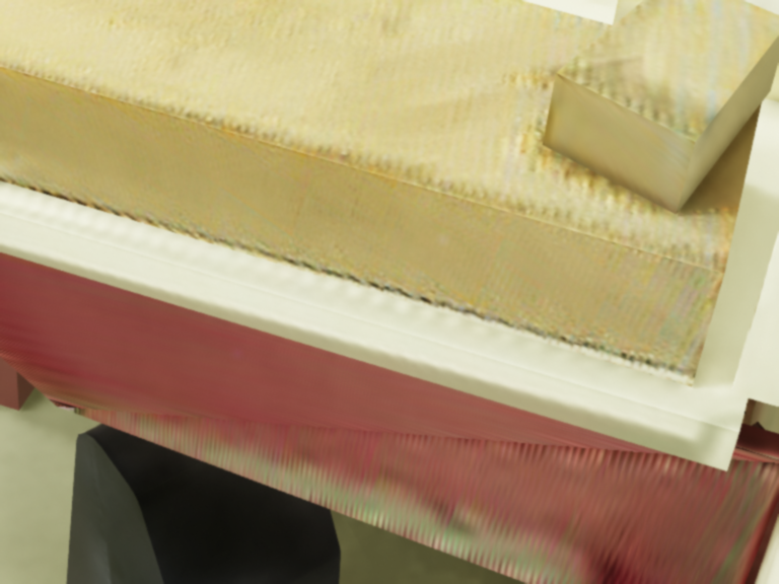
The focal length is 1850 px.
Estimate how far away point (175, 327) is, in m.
1.075
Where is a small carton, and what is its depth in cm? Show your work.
Position in the image: (697, 88)
Edges: (590, 43), (744, 123)
Span in the image = sqrt((744 - 590)**2 + (123 - 43)**2) = 174 px
True span ~ 9.6 cm
Distance from the camera = focal length * true span / span in the image = 1850 * 9.6 / 174 = 102.1 cm
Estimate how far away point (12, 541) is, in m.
1.787
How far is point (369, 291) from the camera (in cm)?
98.6
